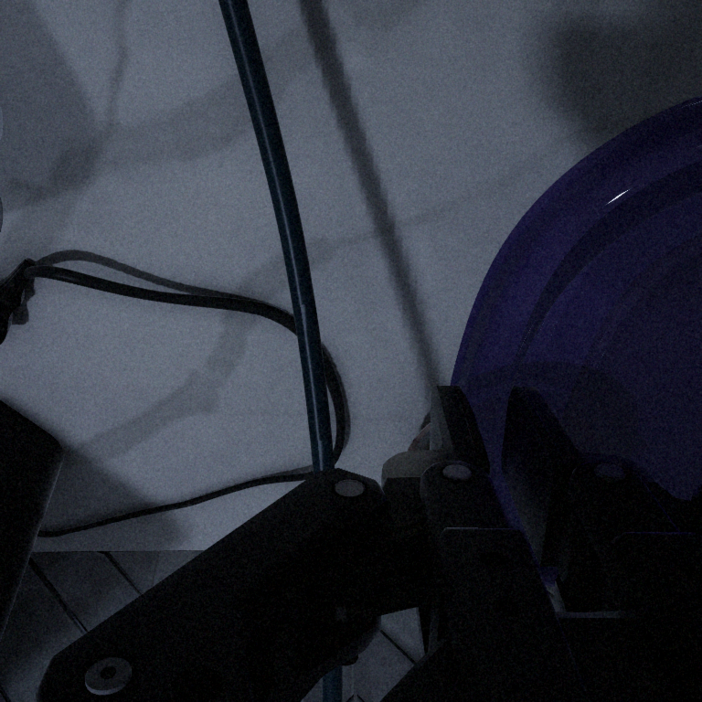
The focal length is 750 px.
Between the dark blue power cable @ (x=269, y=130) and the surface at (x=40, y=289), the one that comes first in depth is the dark blue power cable @ (x=269, y=130).
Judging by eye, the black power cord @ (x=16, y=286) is 37 cm from the camera.
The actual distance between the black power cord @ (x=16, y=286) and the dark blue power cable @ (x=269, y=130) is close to 19 cm.
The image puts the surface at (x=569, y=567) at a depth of 13 cm.
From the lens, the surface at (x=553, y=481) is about 13 cm away.
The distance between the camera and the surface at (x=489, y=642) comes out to 8 cm.
